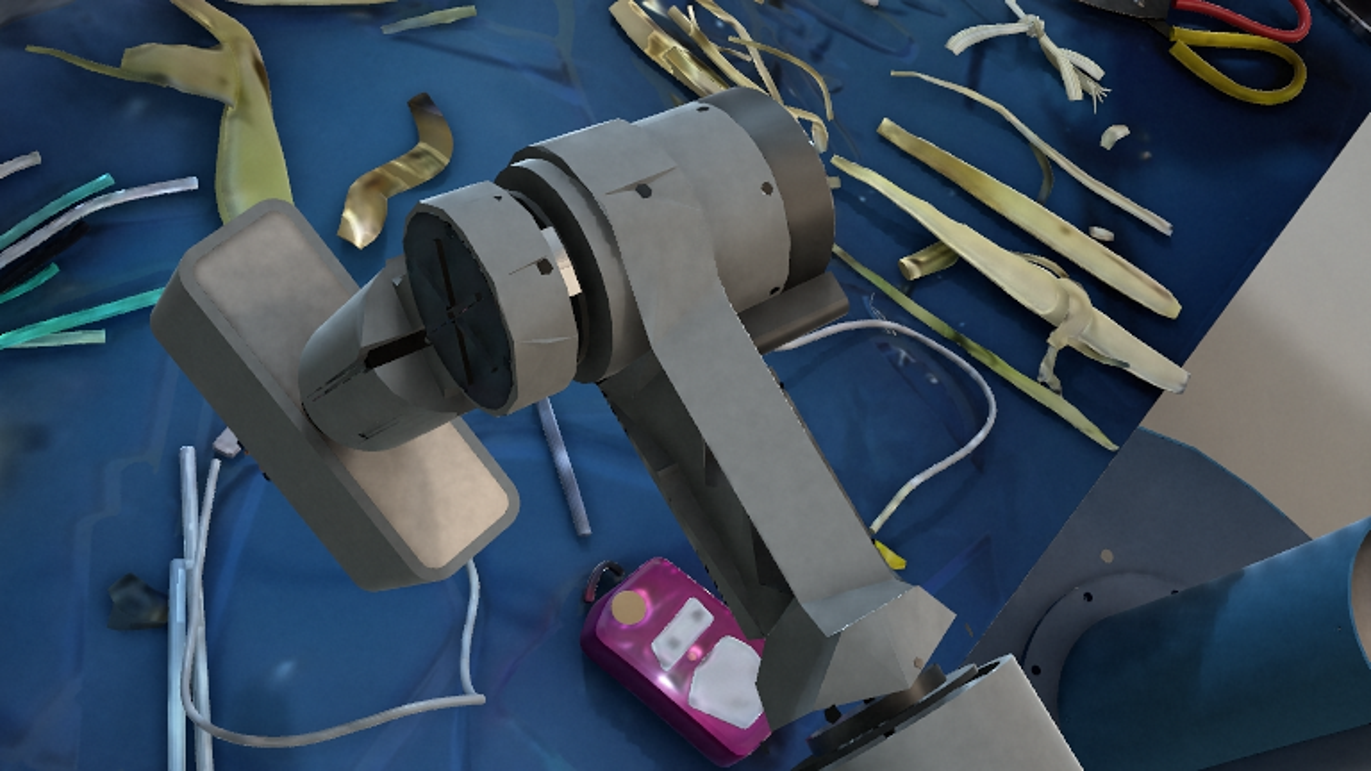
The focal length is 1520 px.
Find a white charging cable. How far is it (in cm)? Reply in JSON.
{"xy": [277, 741], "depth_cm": 63.8}
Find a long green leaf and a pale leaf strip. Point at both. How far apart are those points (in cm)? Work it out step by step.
Long green leaf: pixel (243, 132), depth: about 77.7 cm
Pale leaf strip: pixel (1059, 234), depth: about 90.3 cm
Offset in the image plane: about 45.0 cm
Depth offset = 90.3 - 77.7 = 12.6 cm
Distance = sqrt(offset in the image plane^2 + depth offset^2) = sqrt(45.0^2 + 12.6^2) = 46.7 cm
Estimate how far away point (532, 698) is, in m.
0.733
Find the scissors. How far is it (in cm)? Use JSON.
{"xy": [1155, 9], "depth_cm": 99.6}
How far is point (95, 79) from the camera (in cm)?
79.5
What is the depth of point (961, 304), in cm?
88.1
